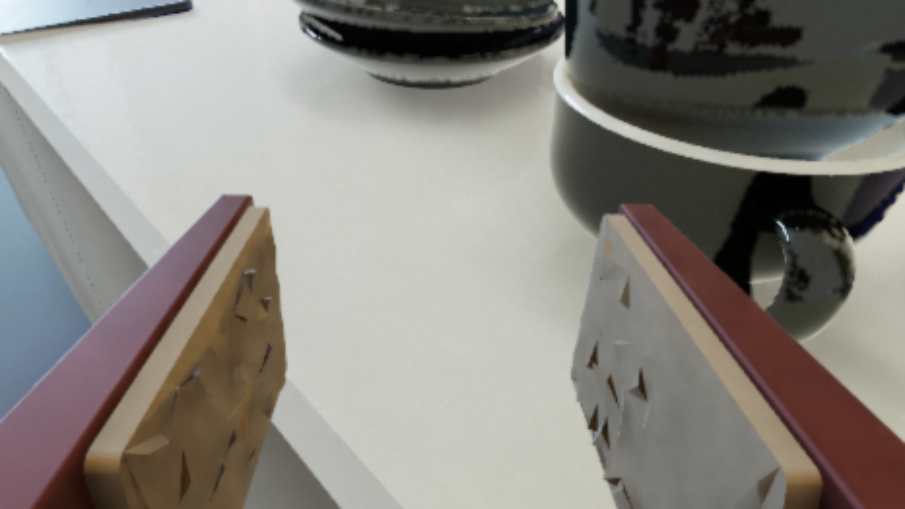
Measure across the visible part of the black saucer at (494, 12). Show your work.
Real size ≈ 12.7 cm
Edges: (291, 1), (549, 23)
Apparent size = sqrt((549 - 291)^2 + (23 - 1)^2) = 259 px
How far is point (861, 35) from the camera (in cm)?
12.1
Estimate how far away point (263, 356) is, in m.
0.06
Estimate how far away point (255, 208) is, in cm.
6.4
